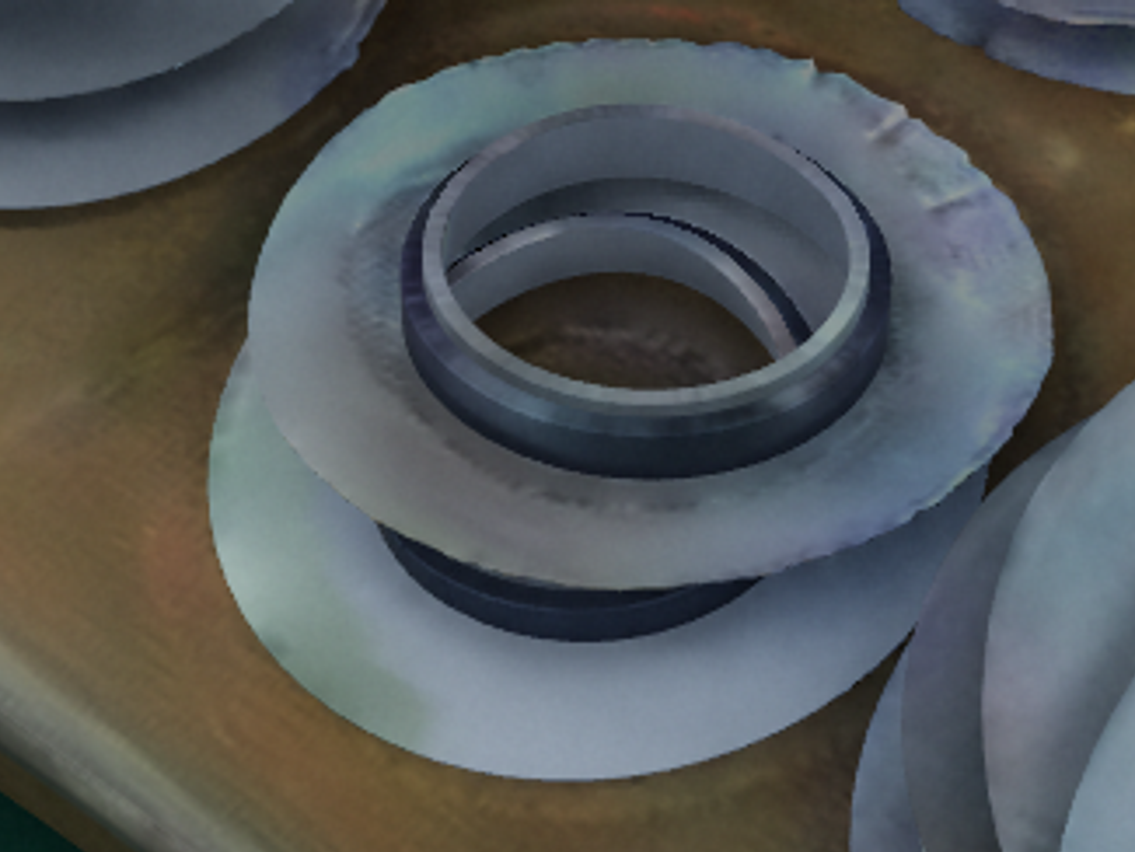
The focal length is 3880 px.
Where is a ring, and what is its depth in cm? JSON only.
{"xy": [874, 382], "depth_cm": 53.8}
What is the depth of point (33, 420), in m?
0.567
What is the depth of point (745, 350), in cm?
55.8
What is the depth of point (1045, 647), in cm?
46.0
